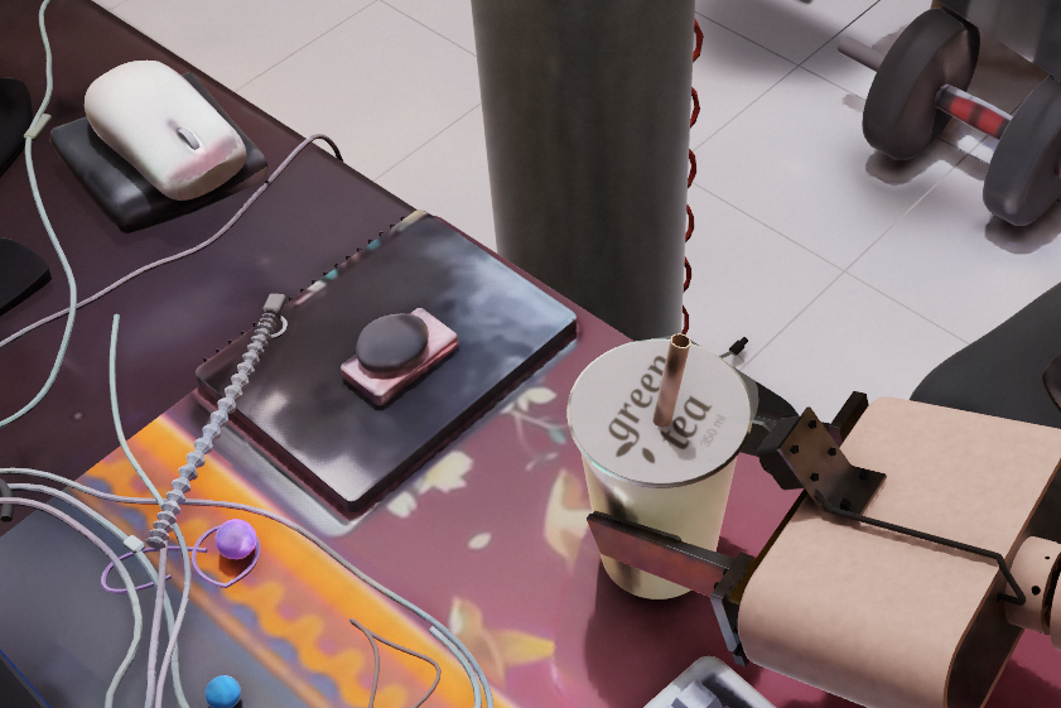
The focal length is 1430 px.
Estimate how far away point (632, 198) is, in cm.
119.0
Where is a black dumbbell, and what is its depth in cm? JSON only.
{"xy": [936, 77], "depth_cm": 190.4}
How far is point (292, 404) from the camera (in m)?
0.80
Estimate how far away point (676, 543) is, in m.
0.64
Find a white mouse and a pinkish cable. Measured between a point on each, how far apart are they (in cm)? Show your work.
White mouse: pixel (174, 112), depth ≈ 88.3 cm
Pinkish cable: pixel (339, 157), depth ≈ 98.7 cm
Gap in the image plane ≈ 8.2 cm
Depth gap = 98.7 - 88.3 = 10.4 cm
Total distance = √(gap in the image plane² + depth gap²) = √(8.2² + 10.4²) = 13.2 cm
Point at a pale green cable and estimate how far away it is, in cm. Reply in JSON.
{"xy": [39, 116], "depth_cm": 93.1}
